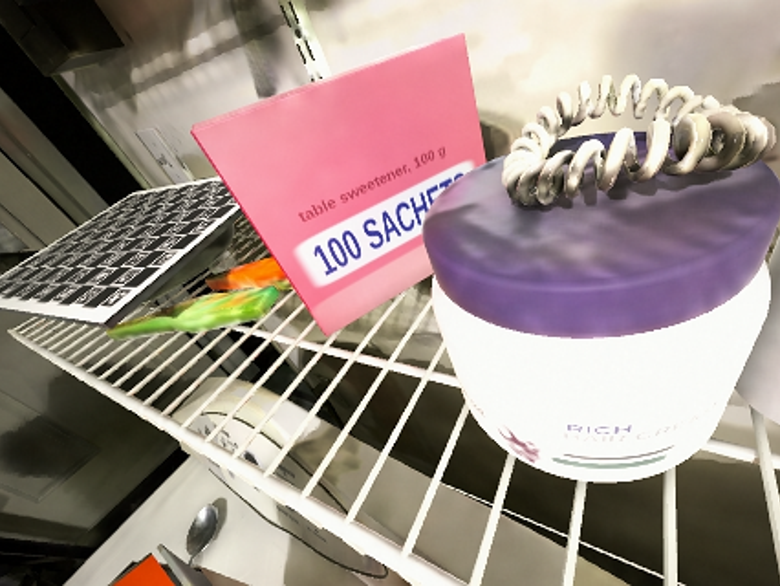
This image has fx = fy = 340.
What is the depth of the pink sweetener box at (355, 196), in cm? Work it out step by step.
True size ≈ 14.5 cm
Edge pixels: (256, 232), (484, 150)
Size in the image = √((484 − 256)² + (232 − 150)²) = 242 px
Distance = focal length × true size ÷ size in the image = 340 × 14.5 ÷ 242 = 20.4 cm
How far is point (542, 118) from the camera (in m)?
0.112
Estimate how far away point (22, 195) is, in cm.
108.2
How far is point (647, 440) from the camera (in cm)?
9.7
